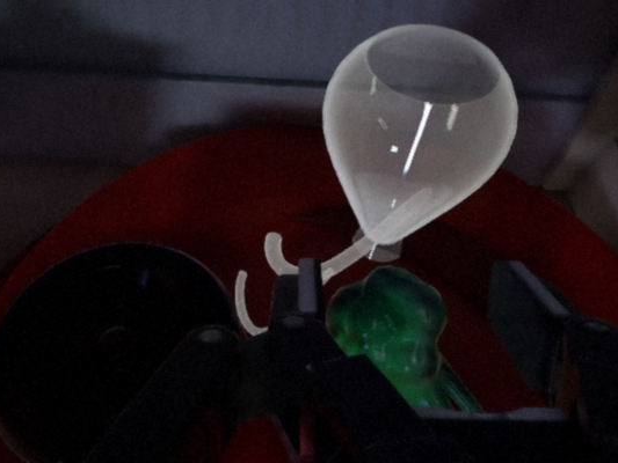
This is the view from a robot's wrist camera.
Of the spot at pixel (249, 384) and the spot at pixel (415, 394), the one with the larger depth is the spot at pixel (415, 394).
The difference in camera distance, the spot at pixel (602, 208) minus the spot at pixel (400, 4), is 4 centimetres.
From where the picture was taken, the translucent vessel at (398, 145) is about 15 centimetres away.
